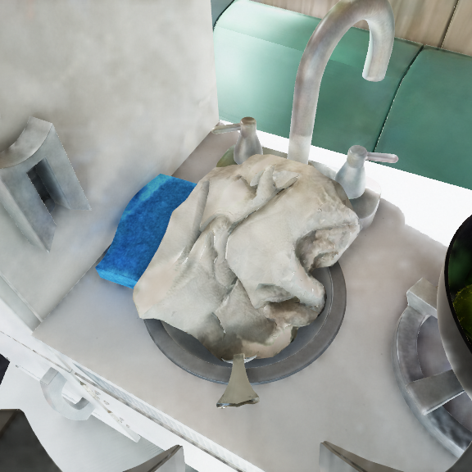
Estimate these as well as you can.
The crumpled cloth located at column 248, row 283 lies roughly 16.9 cm from the fingertips.
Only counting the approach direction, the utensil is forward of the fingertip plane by 5.5 cm.
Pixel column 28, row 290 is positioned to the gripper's left.
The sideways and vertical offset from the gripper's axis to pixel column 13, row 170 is 12.7 cm to the left and 8.1 cm up.
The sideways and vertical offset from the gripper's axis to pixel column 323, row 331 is 5.9 cm to the right and 4.5 cm down.
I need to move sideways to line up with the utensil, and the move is 0.5 cm to the left.
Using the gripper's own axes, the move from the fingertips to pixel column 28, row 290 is 15.4 cm to the left, 1.4 cm down and 14.0 cm forward.
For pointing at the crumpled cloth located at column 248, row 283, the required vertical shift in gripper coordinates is down.
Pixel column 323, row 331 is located 15.6 cm from the end effector's fingertips.
